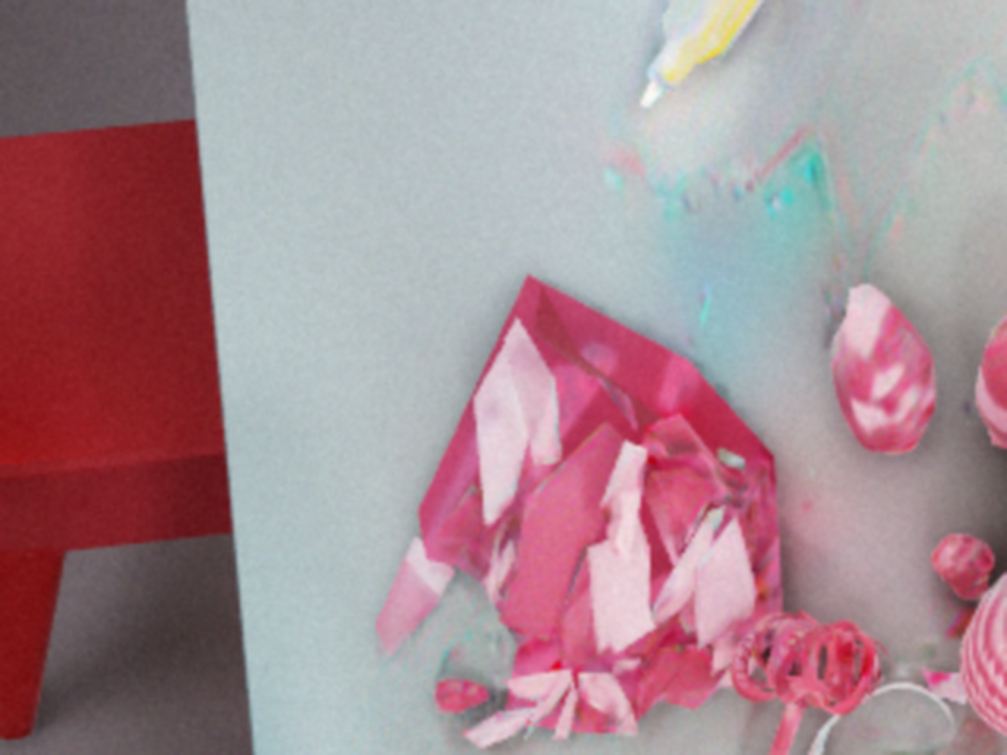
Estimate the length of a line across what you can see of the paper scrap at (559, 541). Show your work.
Actual size ~ 12.6 cm
Edges: (536, 637), (584, 439)
Size in the image = sqrt((584 - 536)**2 + (637 - 439)**2) = 204 px
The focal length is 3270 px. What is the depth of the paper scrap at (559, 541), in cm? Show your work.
Depth = focal length * actual size / size in the image = 3270 * 12.6 / 204 = 202.0 cm
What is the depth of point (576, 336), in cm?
204.1
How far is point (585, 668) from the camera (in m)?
1.977
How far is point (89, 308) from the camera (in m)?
2.356
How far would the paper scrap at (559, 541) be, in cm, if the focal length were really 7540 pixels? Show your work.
Depth = focal length * actual size / size in the image = 7540 * 12.6 / 204 = 465.7 cm
